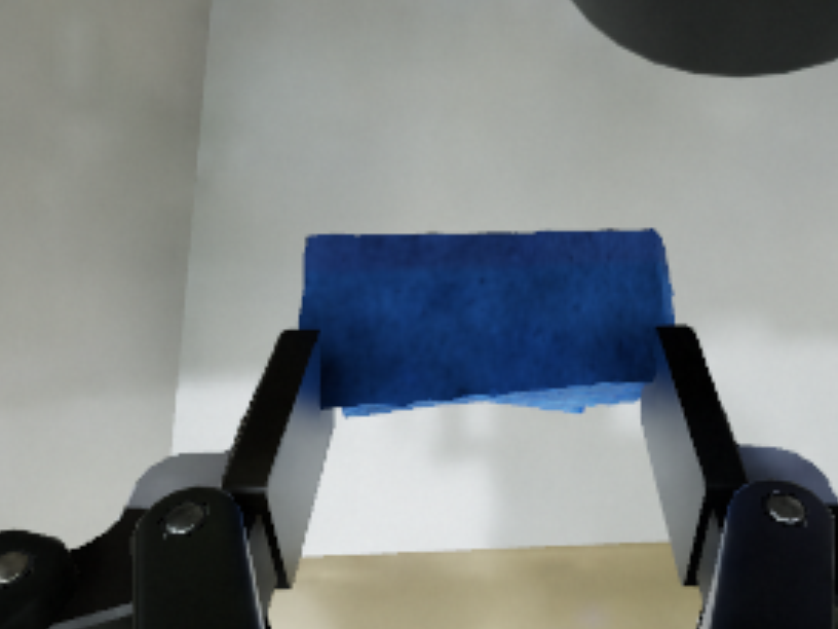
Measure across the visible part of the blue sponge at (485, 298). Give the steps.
Actual size ~ 2.9 cm
Edges: (484, 231), (489, 403)
Apparent size = sqrt((489 - 484)**2 + (403 - 231)**2) = 172 px
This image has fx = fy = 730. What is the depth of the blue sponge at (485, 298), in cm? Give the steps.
Distance = focal length * actual size / apparent size = 730 * 2.9 / 172 = 12.3 cm
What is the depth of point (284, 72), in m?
0.586
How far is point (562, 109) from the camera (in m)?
0.518
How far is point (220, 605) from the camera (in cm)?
7.5
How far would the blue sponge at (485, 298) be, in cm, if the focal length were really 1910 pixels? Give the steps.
Distance = focal length * actual size / apparent size = 1910 * 2.9 / 172 = 32.2 cm
